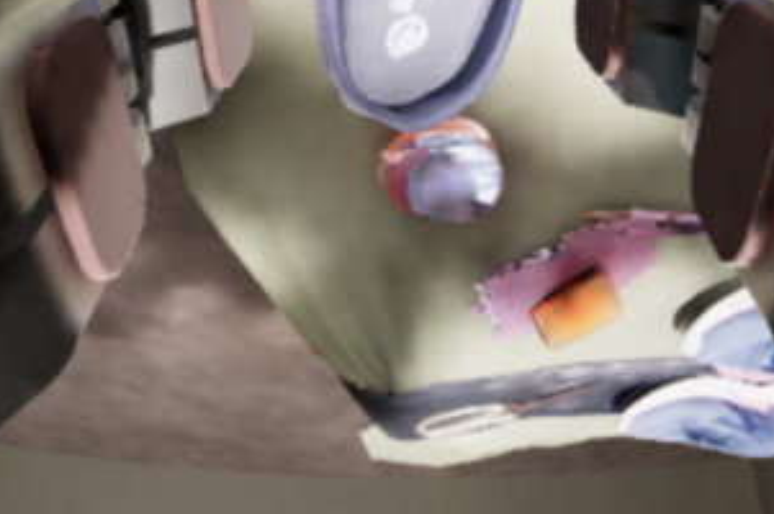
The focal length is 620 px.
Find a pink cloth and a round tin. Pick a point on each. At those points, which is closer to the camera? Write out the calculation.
Pink cloth: pixel (541, 273), depth ≈ 40.0 cm
Round tin: pixel (443, 168), depth ≈ 31.6 cm
Comparison: 31.6 < 40.0
Closer to the camera: round tin
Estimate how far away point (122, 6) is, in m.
0.093
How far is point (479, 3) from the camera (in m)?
0.197
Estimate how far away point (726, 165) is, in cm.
6.8
